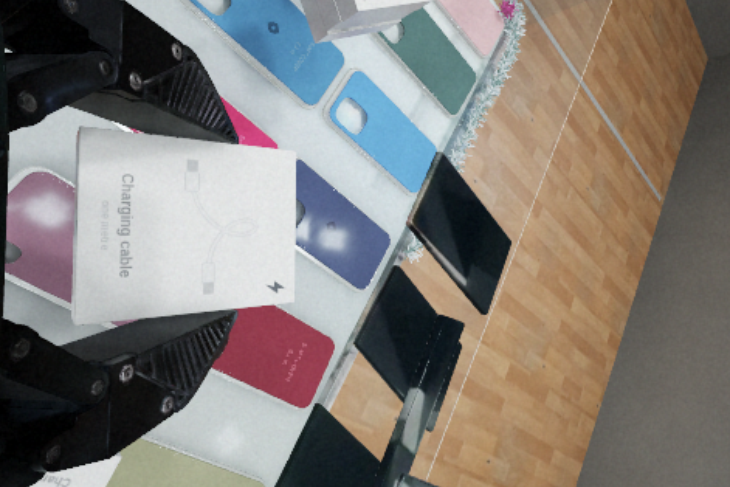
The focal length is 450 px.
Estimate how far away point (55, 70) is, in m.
0.10
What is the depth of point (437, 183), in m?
0.35
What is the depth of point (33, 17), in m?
0.10
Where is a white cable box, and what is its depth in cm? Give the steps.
Pixel: (140, 227)
Opposite edges: (182, 314), (187, 138)
Size in pixels = sqrt((187 - 182)**2 + (314 - 138)**2) = 176 px
True size ~ 6.8 cm
Distance from the camera = focal length * true size / size in pixels = 450 * 6.8 / 176 = 17.4 cm
